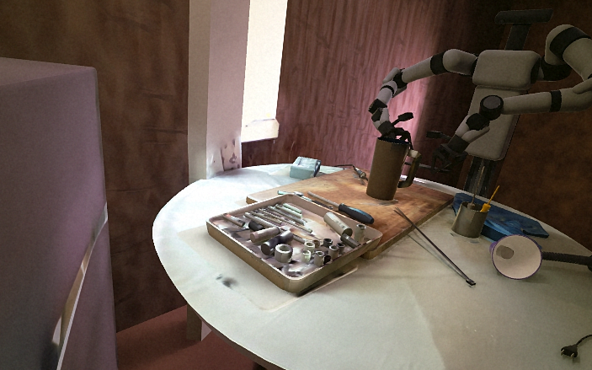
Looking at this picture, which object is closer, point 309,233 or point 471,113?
point 309,233

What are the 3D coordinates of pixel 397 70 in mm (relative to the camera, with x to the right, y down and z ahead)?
(475, -534, 1534)

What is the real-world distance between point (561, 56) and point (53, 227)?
4.788 feet

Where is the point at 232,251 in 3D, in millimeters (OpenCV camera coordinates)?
(-146, 152, 731)

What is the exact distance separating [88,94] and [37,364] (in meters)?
0.608

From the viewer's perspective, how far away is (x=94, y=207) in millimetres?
820

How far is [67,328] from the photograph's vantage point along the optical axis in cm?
54.9

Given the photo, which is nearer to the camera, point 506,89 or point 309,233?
point 309,233

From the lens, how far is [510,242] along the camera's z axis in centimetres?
82.6

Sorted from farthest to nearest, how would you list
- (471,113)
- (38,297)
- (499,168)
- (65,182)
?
(499,168), (471,113), (65,182), (38,297)

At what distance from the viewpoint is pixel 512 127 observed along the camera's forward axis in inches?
51.55

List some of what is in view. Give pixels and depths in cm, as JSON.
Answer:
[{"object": "purple desk lamp", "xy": [523, 257], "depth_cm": 81.5}, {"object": "metallic mug", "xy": [391, 160], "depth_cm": 107.9}, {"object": "tin can", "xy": [465, 222], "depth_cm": 97.8}]

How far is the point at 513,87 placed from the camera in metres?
1.242

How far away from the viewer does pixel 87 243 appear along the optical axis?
72.1cm

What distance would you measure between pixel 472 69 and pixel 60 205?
4.809 ft

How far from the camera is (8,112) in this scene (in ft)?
1.124

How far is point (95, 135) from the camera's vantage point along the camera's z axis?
0.856 meters

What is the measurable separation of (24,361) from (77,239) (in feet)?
0.994
